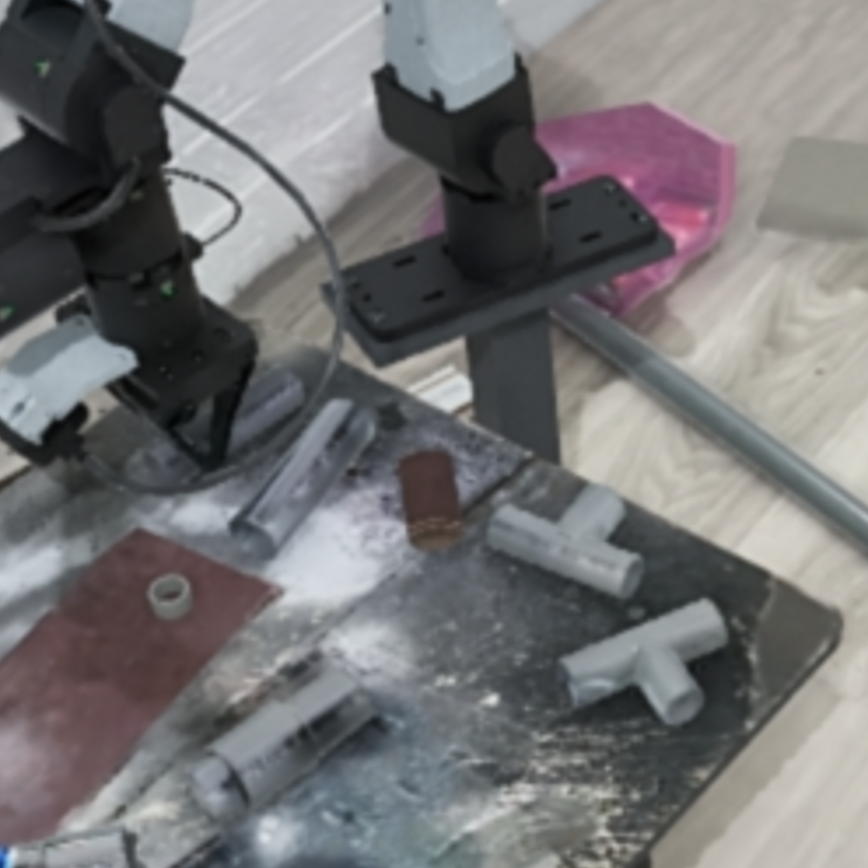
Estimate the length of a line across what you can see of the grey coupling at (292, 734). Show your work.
Physical size ~ 9.9 cm
Opposite edges: (196, 801), (362, 686)
Size in the image = sqrt((362 - 196)**2 + (801 - 686)**2) = 202 px
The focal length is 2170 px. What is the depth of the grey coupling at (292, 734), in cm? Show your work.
Depth = focal length * physical size / size in the image = 2170 * 9.9 / 202 = 106.4 cm
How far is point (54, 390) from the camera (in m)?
1.13
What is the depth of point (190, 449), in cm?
121.7
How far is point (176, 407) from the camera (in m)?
1.16
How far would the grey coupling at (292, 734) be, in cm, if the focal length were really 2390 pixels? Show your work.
Depth = focal length * physical size / size in the image = 2390 * 9.9 / 202 = 117.1 cm
